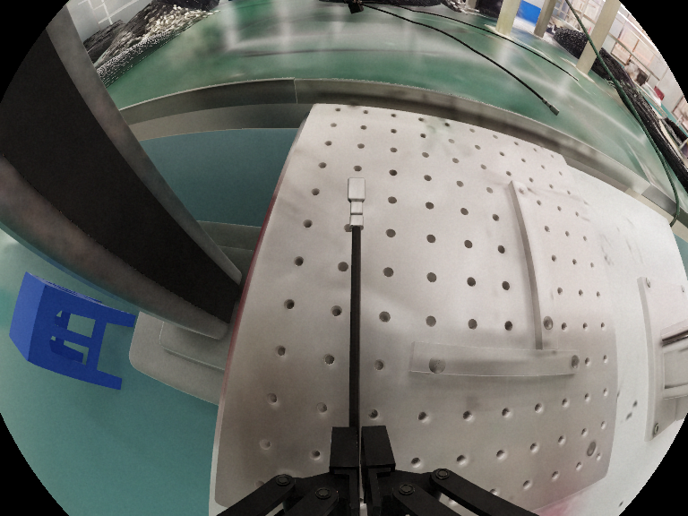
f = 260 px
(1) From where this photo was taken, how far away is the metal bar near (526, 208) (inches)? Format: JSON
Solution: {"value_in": 6.1}
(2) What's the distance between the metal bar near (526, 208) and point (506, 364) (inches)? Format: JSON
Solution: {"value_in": 4.4}
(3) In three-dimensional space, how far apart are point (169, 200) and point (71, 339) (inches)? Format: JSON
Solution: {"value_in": 33.0}
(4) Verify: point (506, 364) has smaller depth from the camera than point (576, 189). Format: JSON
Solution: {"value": true}
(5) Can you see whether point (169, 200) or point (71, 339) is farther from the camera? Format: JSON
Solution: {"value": "point (71, 339)"}
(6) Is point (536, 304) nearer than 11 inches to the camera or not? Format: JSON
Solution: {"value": true}
